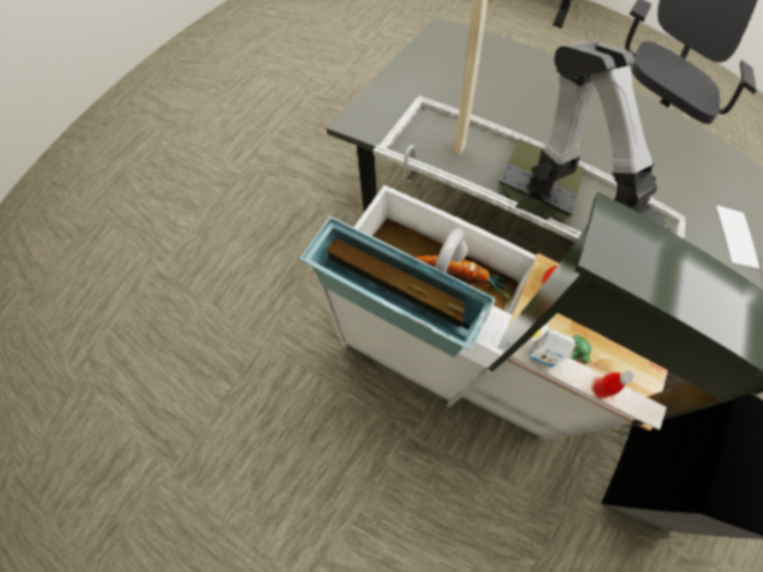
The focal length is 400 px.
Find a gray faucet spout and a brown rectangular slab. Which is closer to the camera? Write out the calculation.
Gray faucet spout: at (450, 248), depth ≈ 60.3 cm
Brown rectangular slab: at (363, 262), depth ≈ 66.5 cm
Depths: 60.3 < 66.5
Closer to the camera: gray faucet spout
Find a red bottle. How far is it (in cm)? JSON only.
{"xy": [606, 384], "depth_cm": 49.4}
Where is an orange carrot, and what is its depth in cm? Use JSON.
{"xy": [453, 266], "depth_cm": 90.6}
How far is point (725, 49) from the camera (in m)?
1.069
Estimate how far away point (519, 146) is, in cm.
96.2
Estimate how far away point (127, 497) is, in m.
1.080
